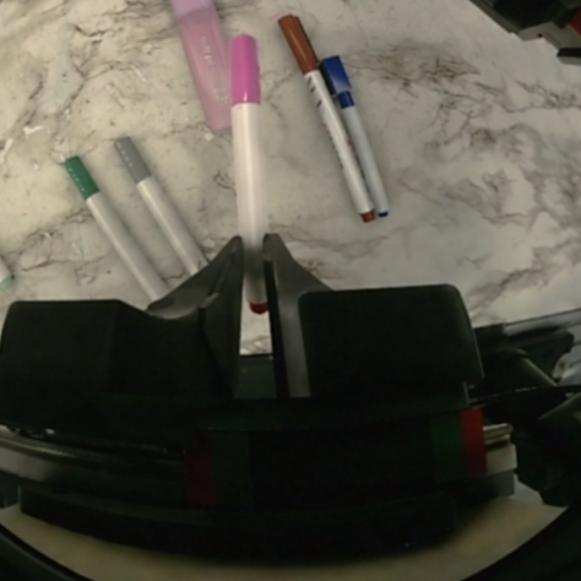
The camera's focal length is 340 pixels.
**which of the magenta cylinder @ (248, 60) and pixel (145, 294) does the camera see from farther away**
Pixel (145, 294)

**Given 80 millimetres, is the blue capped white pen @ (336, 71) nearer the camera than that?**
No

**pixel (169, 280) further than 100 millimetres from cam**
Yes

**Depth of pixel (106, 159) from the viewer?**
Around 185 millimetres

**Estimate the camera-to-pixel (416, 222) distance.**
Around 224 millimetres

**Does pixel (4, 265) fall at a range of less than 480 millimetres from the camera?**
Yes

